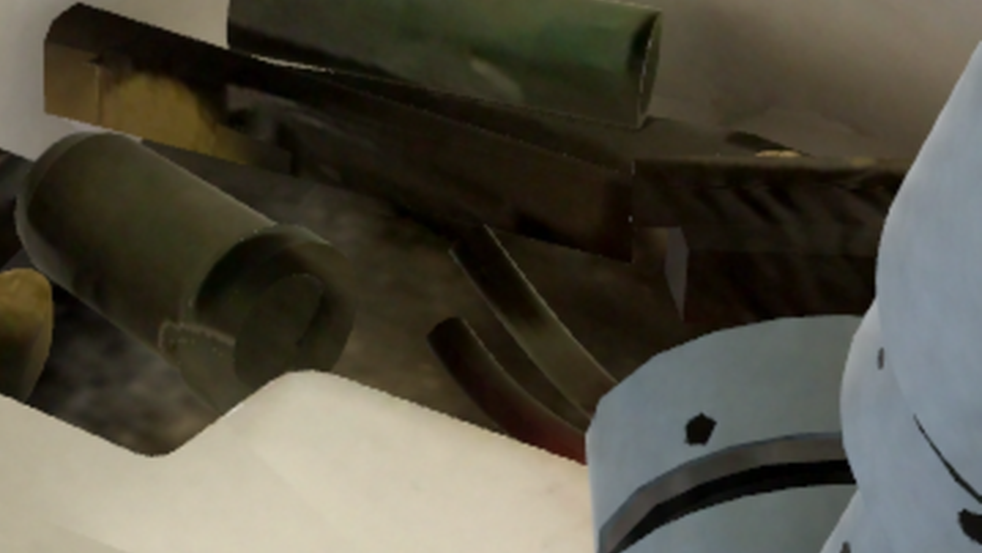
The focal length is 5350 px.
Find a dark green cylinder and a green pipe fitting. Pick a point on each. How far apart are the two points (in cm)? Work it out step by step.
Dark green cylinder: pixel (581, 69), depth ≈ 156.2 cm
Green pipe fitting: pixel (187, 247), depth ≈ 146.6 cm
Offset in the image plane ≈ 12.4 cm
Depth offset = 156.2 - 146.6 = 9.6 cm
Straight-line distance = sqrt(offset in the image plane^2 + depth offset^2) = sqrt(12.4^2 + 9.6^2) = 15.7 cm
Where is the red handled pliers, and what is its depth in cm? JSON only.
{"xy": [540, 329], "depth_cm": 148.9}
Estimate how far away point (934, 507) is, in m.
0.66
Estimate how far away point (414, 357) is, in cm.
150.6
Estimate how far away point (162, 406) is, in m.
1.49
